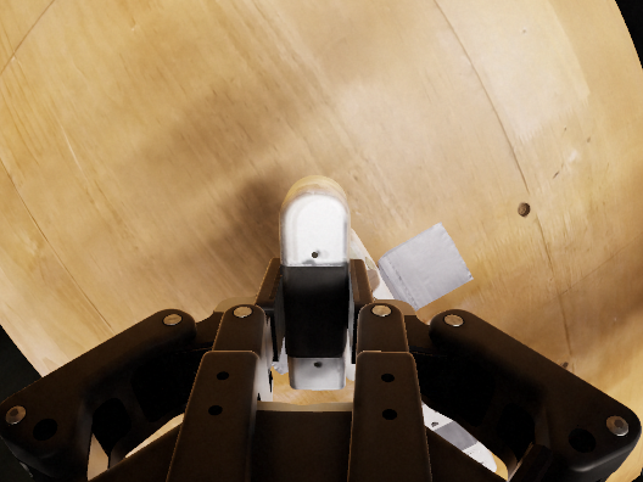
From where the picture was taken, the spot at pixel (32,263) is about 8 inches away.
The photo places the spot at pixel (212,121) at a depth of 7 inches.
The camera sees the spot at pixel (346,171) at a depth of 7 inches.
Going straight from the spot at pixel (138,207) to the spot at pixel (346,171) covers 5 inches.
